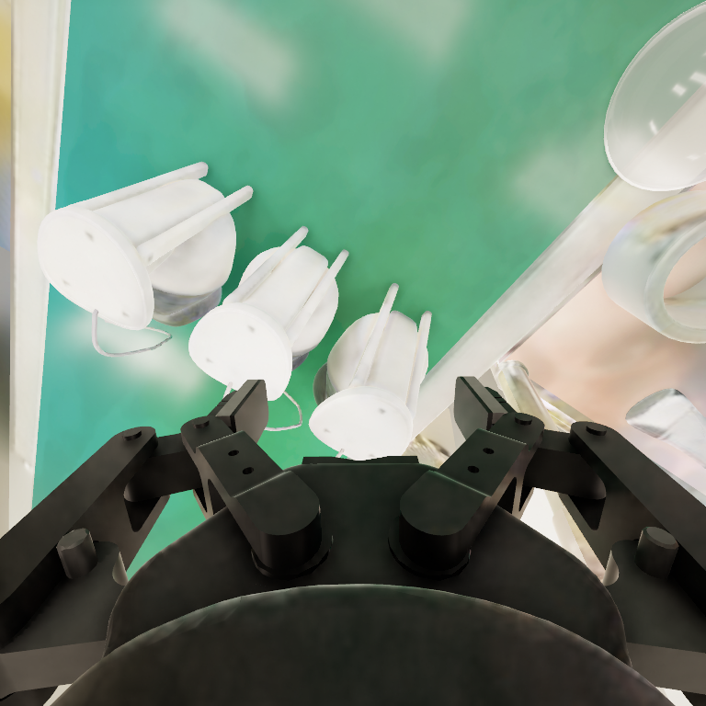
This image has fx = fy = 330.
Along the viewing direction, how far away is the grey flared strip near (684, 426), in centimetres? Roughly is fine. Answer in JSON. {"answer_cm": 35}
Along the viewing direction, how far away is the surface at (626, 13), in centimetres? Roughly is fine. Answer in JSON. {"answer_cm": 21}
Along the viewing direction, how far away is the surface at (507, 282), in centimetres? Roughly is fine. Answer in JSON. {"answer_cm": 31}
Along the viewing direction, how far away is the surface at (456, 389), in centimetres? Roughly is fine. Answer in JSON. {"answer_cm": 14}
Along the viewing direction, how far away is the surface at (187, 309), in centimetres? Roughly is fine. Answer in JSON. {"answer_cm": 30}
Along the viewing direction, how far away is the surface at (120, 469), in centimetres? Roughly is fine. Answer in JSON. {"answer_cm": 8}
